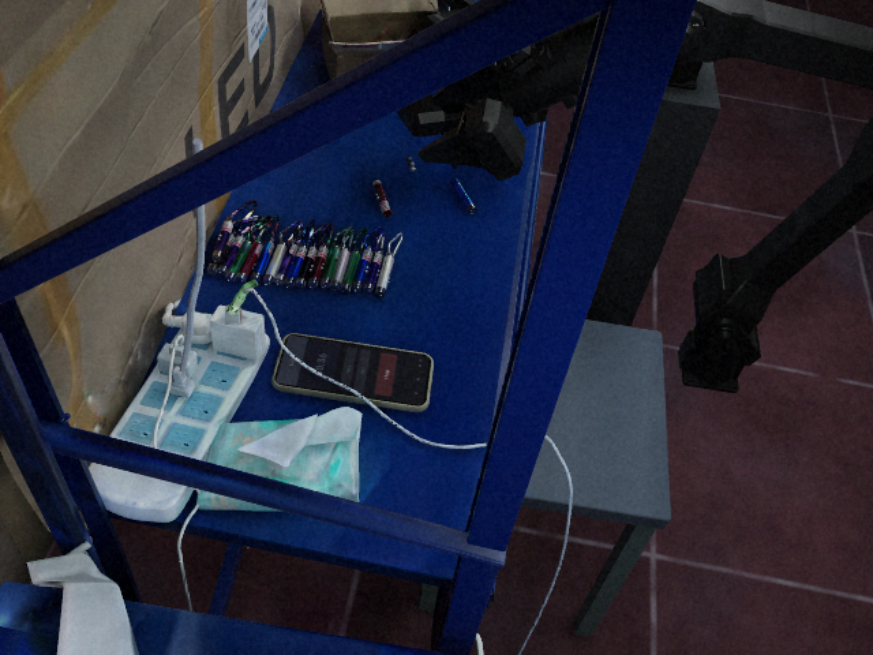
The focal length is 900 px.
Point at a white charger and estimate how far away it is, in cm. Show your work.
Location: (229, 336)
Edge pixels: (210, 326), (265, 338)
Size in pixels = √((265 - 210)² + (338 - 326)²) = 56 px
Actual size ≈ 5.9 cm
Distance from the camera = focal length · actual size / size in pixels = 900 · 5.9 / 56 = 94.8 cm
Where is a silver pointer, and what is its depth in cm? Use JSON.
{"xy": [273, 268], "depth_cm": 108.4}
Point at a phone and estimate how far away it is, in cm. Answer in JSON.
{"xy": [403, 388], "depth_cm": 99.0}
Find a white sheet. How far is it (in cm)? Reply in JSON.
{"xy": [89, 605], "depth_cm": 75.6}
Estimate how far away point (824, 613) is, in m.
1.859
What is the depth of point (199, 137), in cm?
104.2
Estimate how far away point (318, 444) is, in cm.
90.2
